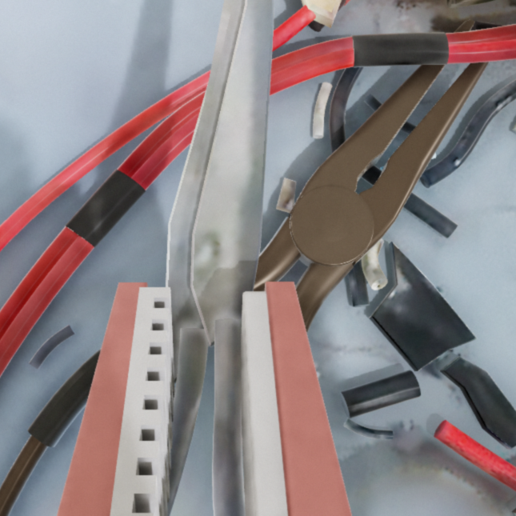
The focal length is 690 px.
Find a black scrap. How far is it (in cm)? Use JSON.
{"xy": [412, 308], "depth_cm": 15.1}
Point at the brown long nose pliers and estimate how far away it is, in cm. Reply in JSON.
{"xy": [324, 212], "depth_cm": 14.8}
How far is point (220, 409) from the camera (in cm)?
9.3
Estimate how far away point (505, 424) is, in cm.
14.6
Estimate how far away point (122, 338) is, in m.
0.082
